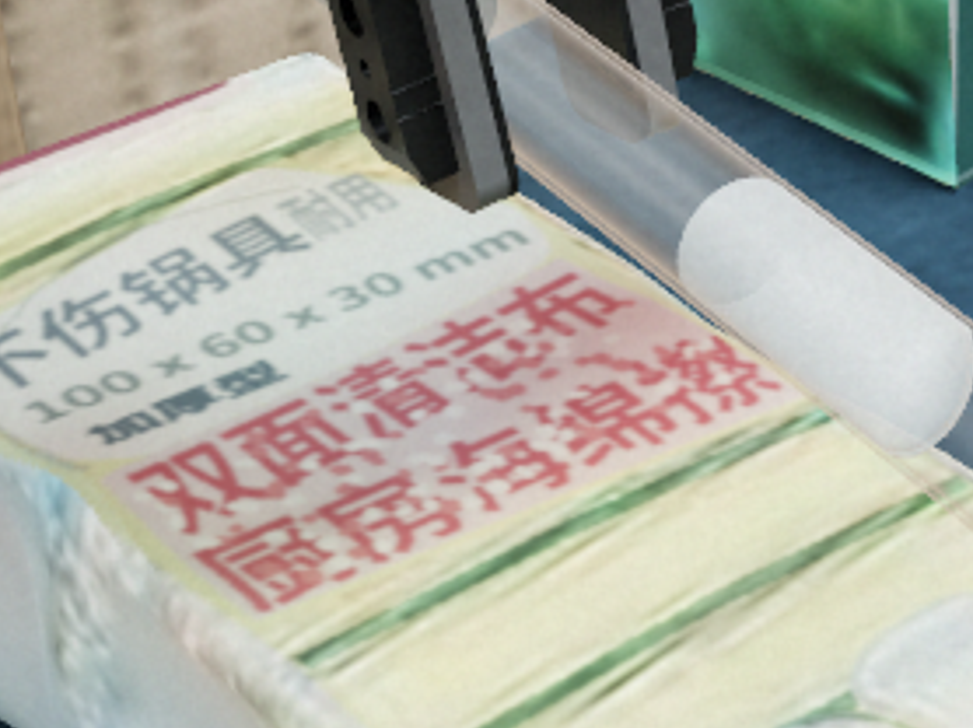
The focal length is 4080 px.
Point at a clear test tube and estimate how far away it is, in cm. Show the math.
Pixel: (673, 208)
Edge pixels: (802, 395), (898, 266)
Span in the image = sqrt((898 - 802)^2 + (395 - 266)^2) = 161 px
True span: about 2.0 cm
Depth = focal length * true span / span in the image = 4080 * 2.0 / 161 = 50.7 cm
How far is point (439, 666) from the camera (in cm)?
56.5
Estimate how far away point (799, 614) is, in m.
0.572
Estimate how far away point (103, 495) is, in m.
0.604
